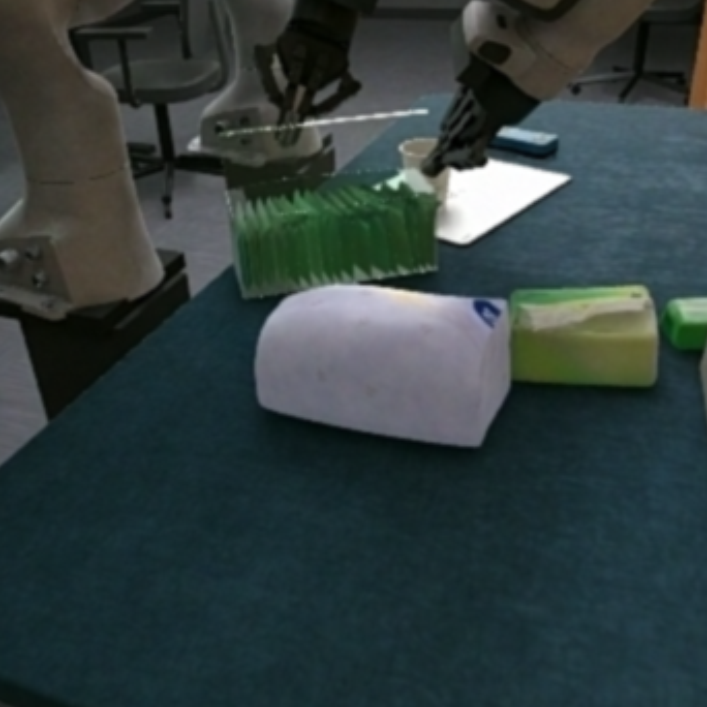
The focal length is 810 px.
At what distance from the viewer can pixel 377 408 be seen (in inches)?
26.15

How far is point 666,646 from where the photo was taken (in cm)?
51.0

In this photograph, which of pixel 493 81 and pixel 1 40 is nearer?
pixel 1 40

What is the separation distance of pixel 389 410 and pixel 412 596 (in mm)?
161

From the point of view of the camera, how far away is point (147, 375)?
2.599 ft

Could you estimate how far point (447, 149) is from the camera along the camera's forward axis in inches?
36.16

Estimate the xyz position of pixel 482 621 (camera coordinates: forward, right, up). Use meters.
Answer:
(0.531, 0.084, -0.173)

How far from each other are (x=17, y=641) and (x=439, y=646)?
0.272 m

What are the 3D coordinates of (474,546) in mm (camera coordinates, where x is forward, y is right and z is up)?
(586, 87, -138)

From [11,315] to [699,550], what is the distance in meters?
0.729

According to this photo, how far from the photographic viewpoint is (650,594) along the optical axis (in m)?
0.544

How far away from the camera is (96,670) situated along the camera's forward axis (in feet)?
1.680

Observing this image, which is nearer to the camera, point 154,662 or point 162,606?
point 154,662

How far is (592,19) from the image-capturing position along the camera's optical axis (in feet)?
2.457

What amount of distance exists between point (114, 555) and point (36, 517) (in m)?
0.082

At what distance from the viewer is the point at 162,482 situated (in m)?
0.658

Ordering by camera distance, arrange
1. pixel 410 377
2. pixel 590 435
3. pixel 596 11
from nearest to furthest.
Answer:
pixel 410 377 → pixel 590 435 → pixel 596 11
